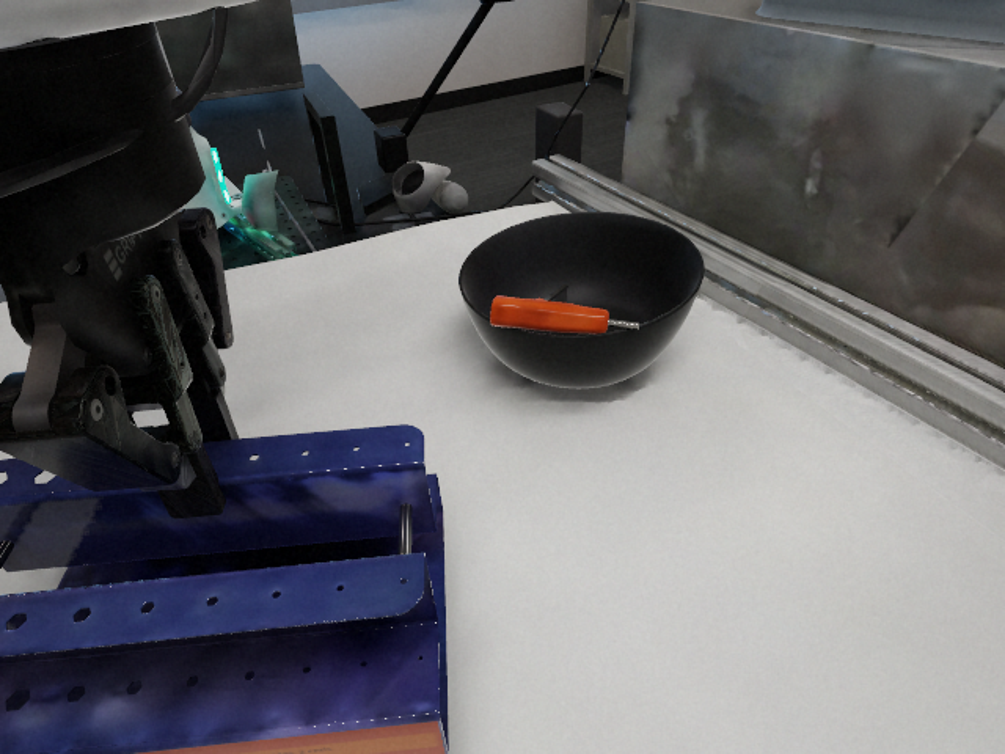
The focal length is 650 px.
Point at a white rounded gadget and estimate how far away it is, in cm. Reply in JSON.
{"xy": [412, 186], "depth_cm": 87.9}
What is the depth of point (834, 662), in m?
0.30
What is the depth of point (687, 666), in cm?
29.7
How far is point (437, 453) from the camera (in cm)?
41.2
